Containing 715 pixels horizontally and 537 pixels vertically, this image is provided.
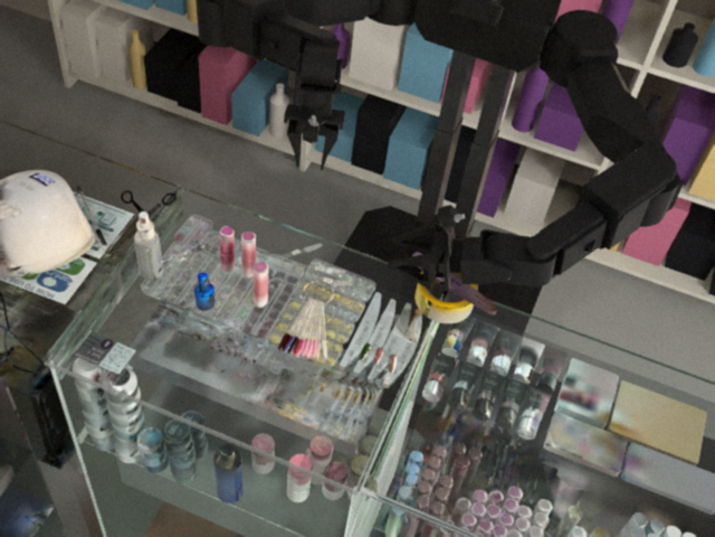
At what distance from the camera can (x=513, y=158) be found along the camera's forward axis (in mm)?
3146

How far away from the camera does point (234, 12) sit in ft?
5.310

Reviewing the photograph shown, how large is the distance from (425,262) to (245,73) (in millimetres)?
2083

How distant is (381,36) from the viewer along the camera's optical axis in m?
2.791

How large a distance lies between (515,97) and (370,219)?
2.087 feet

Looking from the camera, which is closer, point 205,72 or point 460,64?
point 460,64

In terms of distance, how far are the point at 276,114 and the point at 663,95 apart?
1314mm

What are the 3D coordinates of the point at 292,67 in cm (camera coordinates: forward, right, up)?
(159.2, -11.6, 35.4)

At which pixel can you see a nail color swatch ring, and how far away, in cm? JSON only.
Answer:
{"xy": [307, 327], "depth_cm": 155.7}

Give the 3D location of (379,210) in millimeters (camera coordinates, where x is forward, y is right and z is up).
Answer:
(2898, 70, 185)

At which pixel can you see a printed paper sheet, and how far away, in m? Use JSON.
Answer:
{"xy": [112, 223], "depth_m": 1.676}

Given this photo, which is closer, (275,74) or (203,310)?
(203,310)

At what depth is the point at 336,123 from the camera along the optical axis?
1.536 m

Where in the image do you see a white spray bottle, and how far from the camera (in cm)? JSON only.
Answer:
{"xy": [148, 272], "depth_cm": 157.9}

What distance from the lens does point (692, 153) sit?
268.3 centimetres

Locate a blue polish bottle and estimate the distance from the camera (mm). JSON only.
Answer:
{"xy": [205, 305], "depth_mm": 1555}

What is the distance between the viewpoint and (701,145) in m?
2.652

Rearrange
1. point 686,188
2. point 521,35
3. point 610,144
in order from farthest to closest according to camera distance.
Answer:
point 686,188, point 521,35, point 610,144

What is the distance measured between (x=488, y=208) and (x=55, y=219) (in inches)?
72.72

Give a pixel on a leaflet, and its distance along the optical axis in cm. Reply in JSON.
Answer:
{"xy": [51, 283], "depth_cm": 157.6}

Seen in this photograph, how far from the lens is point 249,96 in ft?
10.506

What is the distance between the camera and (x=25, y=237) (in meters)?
1.548
